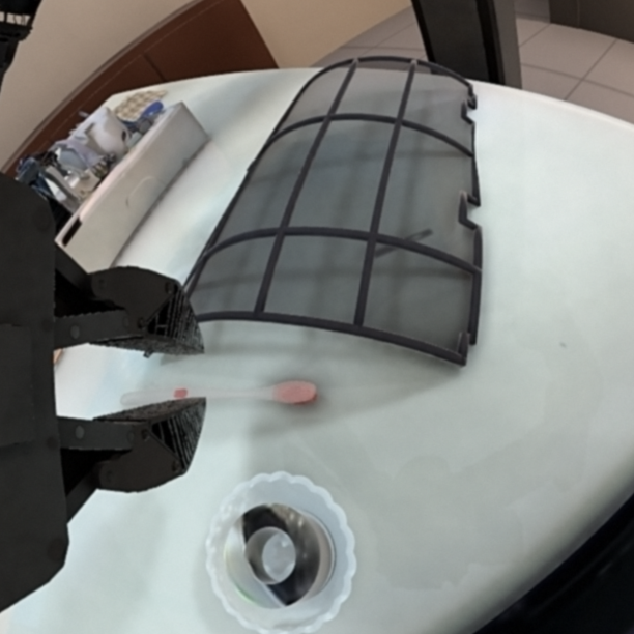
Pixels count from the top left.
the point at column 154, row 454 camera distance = 5 inches.
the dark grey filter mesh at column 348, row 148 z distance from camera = 10 inches.
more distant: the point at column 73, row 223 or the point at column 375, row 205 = The point at column 73, row 223.
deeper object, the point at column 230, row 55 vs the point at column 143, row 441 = The point at column 230, row 55.
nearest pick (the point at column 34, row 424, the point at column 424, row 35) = The point at column 34, row 424.
